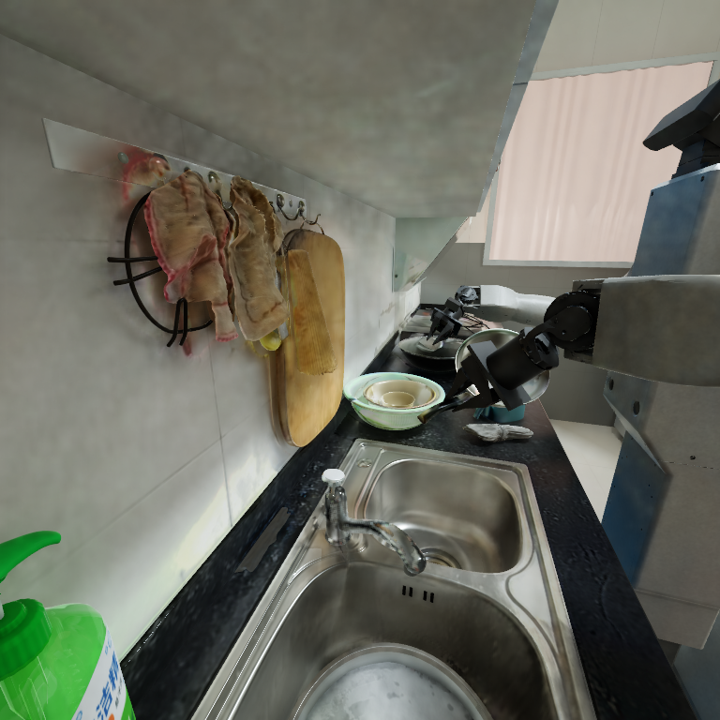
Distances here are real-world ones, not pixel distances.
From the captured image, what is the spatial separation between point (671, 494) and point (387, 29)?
0.81 metres

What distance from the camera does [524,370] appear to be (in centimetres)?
44.2

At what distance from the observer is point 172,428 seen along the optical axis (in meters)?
0.39

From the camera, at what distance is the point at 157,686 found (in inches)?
15.25

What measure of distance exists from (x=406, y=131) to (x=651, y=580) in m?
0.91

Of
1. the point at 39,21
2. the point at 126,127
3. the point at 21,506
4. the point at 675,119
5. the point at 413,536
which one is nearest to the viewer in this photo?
the point at 39,21

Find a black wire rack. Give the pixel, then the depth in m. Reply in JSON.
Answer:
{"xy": [132, 278], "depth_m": 0.302}

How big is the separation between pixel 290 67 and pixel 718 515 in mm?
911

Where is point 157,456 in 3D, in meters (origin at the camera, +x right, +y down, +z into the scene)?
(-0.218, 0.103, 0.375)

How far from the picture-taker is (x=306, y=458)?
757mm

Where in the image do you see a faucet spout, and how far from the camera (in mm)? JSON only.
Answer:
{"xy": [371, 527], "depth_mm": 455}

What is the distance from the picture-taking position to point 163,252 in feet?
1.07

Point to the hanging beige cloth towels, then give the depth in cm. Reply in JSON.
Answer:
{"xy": [258, 284], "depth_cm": 42.3}

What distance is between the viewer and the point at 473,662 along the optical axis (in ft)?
1.74

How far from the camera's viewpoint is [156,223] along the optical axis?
31.3cm

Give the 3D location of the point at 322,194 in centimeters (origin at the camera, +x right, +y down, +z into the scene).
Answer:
(-8.0, -34.7, 73.3)

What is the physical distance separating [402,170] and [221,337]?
43.5 centimetres

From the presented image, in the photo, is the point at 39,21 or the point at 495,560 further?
the point at 495,560

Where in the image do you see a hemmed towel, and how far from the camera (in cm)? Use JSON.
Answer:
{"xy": [187, 214], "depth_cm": 32.2}

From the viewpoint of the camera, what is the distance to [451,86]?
290 millimetres

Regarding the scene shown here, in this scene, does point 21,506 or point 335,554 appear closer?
point 21,506
